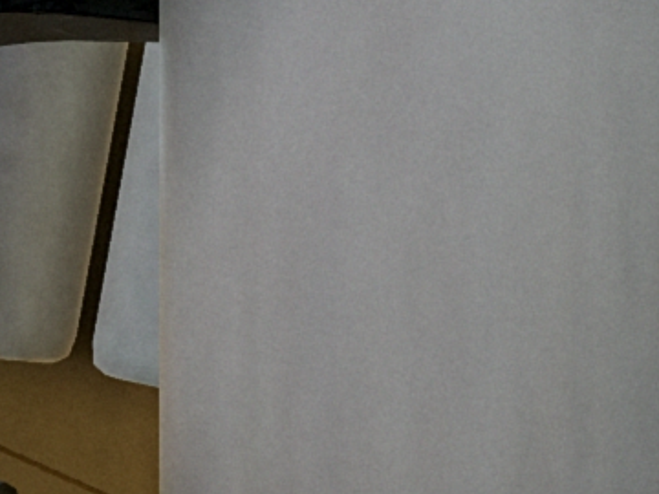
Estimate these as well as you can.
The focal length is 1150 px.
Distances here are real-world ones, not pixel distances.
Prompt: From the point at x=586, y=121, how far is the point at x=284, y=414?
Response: About 1.2 in.

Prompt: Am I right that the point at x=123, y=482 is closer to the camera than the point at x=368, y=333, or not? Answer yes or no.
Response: No.

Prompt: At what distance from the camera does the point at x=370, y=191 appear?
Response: About 3.3 in.

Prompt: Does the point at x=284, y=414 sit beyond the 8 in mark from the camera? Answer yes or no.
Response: No.

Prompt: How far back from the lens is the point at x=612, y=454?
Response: About 3.2 in.

